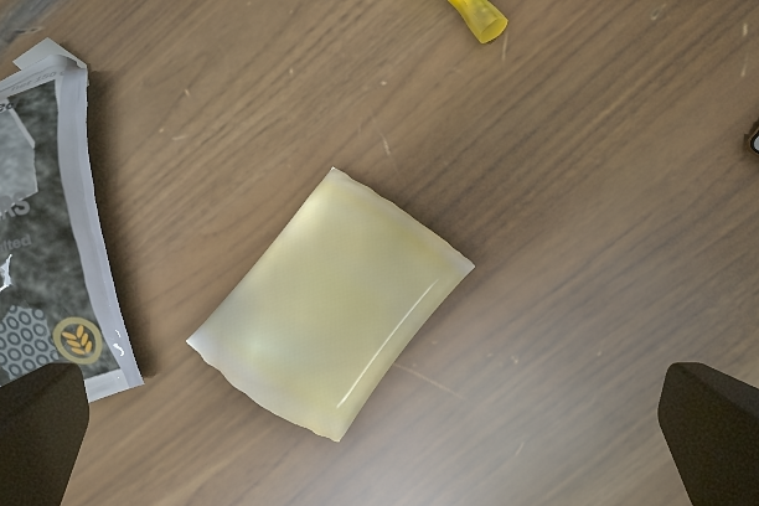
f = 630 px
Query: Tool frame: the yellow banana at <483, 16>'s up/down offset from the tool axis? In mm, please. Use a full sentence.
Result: In gripper coordinates, the vertical delta from the gripper's pointing axis to the yellow banana at <483, 16> is 45mm up.
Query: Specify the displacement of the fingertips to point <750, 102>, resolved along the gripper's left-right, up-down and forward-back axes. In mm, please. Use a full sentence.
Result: My fingers reach point <750, 102> once I move 161mm right, 14mm up and 185mm forward.
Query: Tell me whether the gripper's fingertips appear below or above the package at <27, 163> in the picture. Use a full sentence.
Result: In the picture, the gripper's fingertips are below the package at <27, 163>.
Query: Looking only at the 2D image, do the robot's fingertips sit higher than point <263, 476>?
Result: Yes.
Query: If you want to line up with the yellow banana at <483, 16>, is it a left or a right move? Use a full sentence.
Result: In the photo, the yellow banana at <483, 16> is found to the right of the gripper.
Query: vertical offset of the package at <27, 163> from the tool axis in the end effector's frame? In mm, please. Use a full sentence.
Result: The TCP, moving up or down in gripper coordinates to center on the package at <27, 163>, needs to go 13mm down.
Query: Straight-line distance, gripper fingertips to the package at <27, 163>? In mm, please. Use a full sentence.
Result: From the end effector fingertips to the package at <27, 163> it is 236mm.
